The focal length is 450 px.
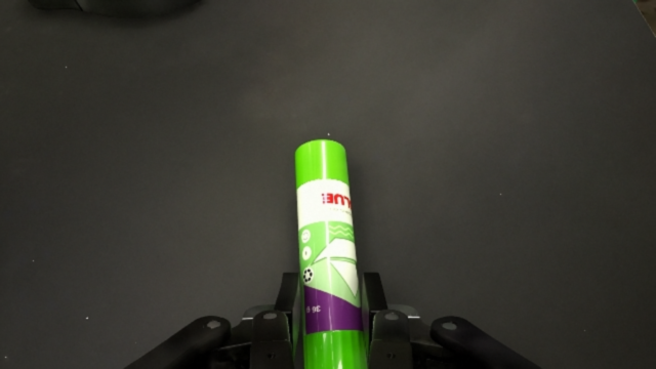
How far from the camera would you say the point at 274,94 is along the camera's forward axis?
28.1 cm

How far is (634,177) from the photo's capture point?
0.843ft

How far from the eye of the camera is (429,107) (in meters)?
0.277

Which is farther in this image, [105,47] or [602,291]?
[105,47]

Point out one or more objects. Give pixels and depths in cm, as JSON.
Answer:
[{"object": "green glue stick", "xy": [330, 198], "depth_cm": 20.7}]

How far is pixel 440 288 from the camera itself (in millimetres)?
230

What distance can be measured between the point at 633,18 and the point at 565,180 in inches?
5.68

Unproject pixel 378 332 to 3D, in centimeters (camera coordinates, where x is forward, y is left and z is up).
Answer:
(14.4, -1.6, -4.8)

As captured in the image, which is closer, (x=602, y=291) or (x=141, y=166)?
(x=602, y=291)

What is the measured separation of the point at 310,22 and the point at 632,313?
10.06 inches

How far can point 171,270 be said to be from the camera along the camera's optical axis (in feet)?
0.769

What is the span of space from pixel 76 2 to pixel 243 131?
6.08 inches

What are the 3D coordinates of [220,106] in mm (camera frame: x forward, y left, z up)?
(278, 67, 49)

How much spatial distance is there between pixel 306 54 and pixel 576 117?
173 millimetres

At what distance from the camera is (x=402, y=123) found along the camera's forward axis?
27.2 centimetres

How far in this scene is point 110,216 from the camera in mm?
247

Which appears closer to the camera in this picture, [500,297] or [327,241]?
[327,241]

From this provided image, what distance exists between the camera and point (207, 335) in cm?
14.2
